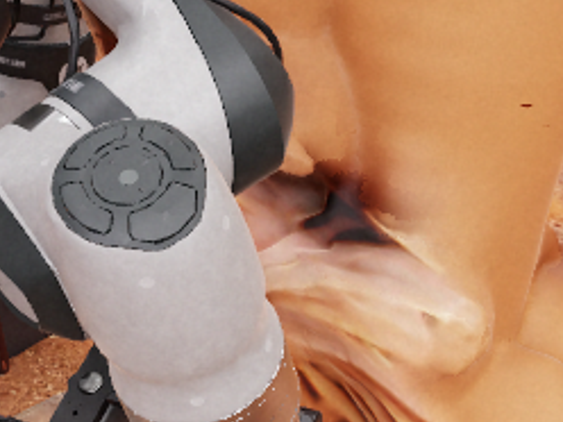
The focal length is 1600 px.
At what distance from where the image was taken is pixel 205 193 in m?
0.694

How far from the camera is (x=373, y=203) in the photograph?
997 millimetres

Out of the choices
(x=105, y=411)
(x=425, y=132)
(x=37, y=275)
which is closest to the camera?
(x=37, y=275)

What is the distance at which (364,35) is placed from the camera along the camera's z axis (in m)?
0.975

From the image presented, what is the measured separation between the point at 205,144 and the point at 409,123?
8.97 inches

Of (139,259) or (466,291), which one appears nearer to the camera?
(139,259)

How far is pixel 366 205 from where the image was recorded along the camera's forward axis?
1.000 meters

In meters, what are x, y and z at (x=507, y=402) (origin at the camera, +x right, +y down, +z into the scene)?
(0.143, 0.122, 1.039)

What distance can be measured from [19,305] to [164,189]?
0.132 metres

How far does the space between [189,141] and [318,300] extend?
0.977 feet

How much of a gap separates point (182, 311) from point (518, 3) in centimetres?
34.1

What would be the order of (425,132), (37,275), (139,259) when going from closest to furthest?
1. (139,259)
2. (37,275)
3. (425,132)

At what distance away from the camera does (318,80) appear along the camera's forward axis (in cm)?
98.4

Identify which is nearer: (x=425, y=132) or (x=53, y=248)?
(x=53, y=248)

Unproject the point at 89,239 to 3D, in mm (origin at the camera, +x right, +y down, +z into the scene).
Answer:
(-82, 12, 681)

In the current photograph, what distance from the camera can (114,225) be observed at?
68.0cm

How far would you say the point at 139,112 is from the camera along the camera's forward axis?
0.773 m

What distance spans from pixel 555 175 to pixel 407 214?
11.0 cm

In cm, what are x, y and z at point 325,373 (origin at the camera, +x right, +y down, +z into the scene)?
(2.8, 10.3, 102.5)

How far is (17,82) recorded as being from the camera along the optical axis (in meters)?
1.484

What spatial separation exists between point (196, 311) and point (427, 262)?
12.22 inches

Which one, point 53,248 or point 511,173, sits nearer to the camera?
point 53,248

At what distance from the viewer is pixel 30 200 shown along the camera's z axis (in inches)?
28.77
